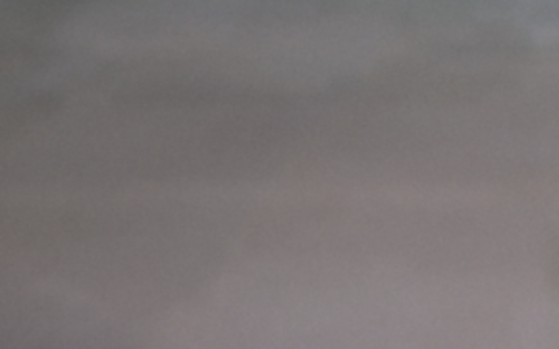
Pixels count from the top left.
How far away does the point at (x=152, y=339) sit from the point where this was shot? Maybe 9.1 cm.
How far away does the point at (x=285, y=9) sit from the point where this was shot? Maybe 12.6 cm.
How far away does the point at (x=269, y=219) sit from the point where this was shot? Maybe 10.1 cm.
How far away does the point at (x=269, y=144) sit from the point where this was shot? Maybe 10.8 cm.
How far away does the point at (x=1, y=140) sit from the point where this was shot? Maybe 11.2 cm.
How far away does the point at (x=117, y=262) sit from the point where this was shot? Maybe 9.8 cm.
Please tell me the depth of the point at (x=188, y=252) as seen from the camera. Maybe 9.8 cm.
